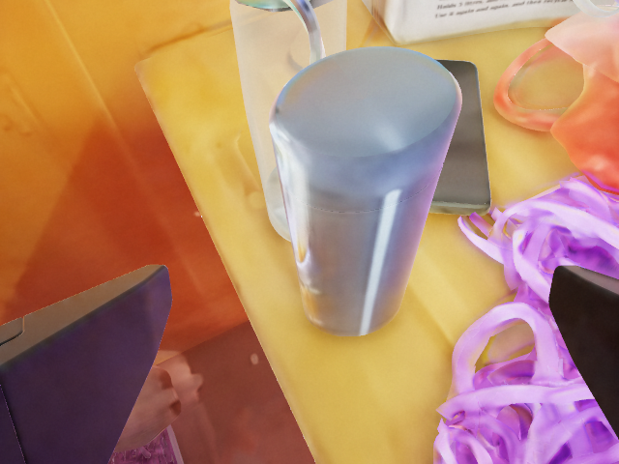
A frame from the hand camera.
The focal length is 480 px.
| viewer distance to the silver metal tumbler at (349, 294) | 0.25 m |
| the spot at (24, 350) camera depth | 0.07 m |
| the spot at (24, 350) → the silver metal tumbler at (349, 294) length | 0.19 m |
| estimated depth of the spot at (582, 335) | 0.10 m |
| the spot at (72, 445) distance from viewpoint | 0.08 m |
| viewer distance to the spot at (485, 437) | 0.25 m |
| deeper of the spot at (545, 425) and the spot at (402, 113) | the spot at (545, 425) |
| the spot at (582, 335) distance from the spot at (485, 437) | 0.18 m |
